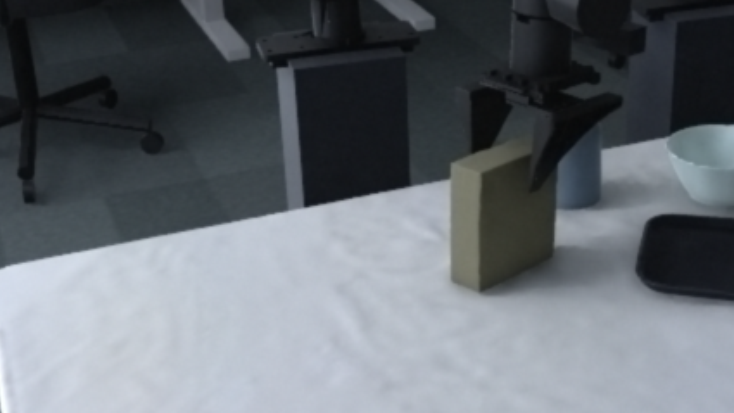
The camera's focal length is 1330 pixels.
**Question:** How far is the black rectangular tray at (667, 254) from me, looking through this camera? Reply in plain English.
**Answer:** In this image, the depth of the black rectangular tray at (667, 254) is roughly 1.31 metres.

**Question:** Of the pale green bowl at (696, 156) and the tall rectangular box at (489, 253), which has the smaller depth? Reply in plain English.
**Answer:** Of the pale green bowl at (696, 156) and the tall rectangular box at (489, 253), the one in front from the camera's view is the tall rectangular box.

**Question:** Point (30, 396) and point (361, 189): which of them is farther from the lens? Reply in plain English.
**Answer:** Out of point (30, 396) and point (361, 189), the one further from the camera is point (361, 189).

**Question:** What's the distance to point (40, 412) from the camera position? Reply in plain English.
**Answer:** The depth of point (40, 412) is 1.12 metres.

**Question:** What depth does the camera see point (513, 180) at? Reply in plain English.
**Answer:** The scene depth at point (513, 180) is 1.25 metres.

